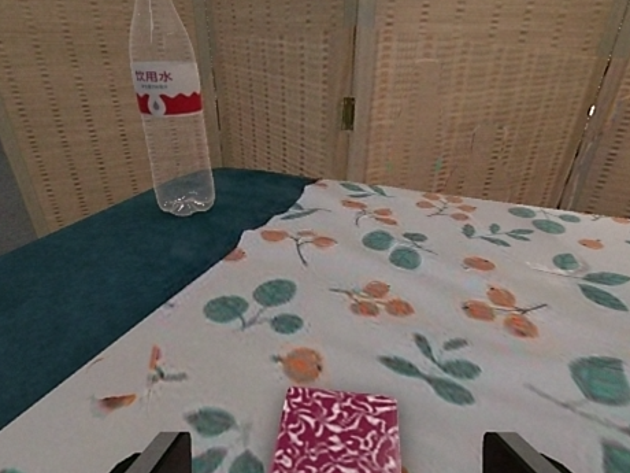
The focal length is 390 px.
How far from the camera would you say the clear water bottle located at [170, 87] is? Roughly is fine.
36 centimeters.

How far apart, point to point, are the clear water bottle located at [170, 87] and the spot at pixel [296, 235]? Roughly is fine.
18 centimeters.

Is the spot at pixel [167, 369] in excess of 47 centimeters from the lens?
No.

Please report the distance between the lens and the spot at pixel [296, 235]. Roughly is fine.
38 centimeters.

